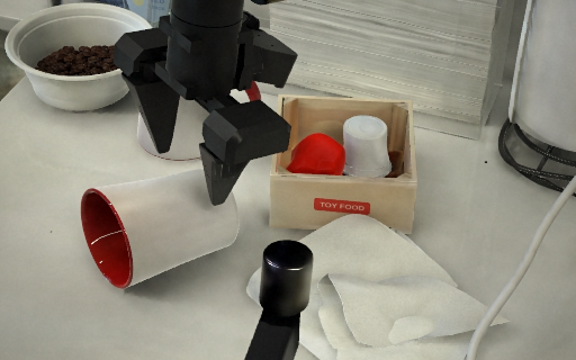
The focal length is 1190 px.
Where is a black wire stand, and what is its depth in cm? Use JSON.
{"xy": [504, 152], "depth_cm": 118.4}
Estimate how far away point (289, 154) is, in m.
1.18
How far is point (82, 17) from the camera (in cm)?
130.1
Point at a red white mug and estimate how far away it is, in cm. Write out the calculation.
Location: (124, 227)
Edge pixels: (144, 180), (178, 265)
Apparent span = √((178 - 144)² + (265 - 180)²) = 92 px
Real span ≈ 7.9 cm
Depth = focal length × real span / apparent span = 1190 × 7.9 / 92 = 102.2 cm
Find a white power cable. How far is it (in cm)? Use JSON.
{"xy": [482, 326], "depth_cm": 91.5}
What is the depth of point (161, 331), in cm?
98.8
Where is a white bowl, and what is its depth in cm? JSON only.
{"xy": [86, 95], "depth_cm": 121.6}
